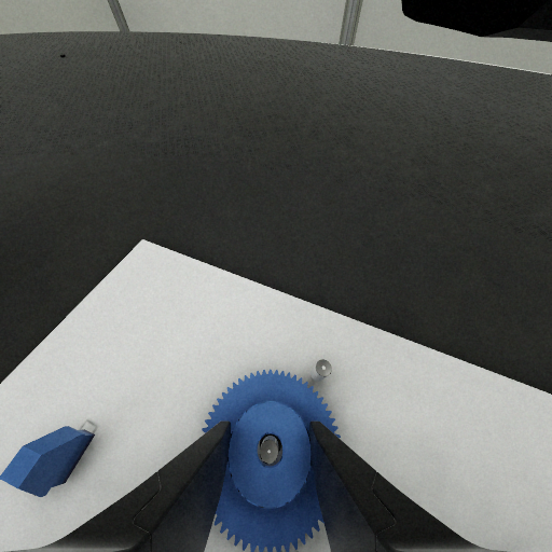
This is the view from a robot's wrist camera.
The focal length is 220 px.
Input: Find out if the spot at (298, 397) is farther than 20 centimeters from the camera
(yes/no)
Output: No.
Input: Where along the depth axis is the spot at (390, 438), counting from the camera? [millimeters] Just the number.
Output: 104
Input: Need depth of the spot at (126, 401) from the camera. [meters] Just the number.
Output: 0.113
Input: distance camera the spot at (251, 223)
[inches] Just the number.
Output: 7.4
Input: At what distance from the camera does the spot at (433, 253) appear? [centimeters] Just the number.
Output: 17.0
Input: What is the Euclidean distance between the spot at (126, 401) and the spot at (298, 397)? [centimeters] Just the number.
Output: 8.8
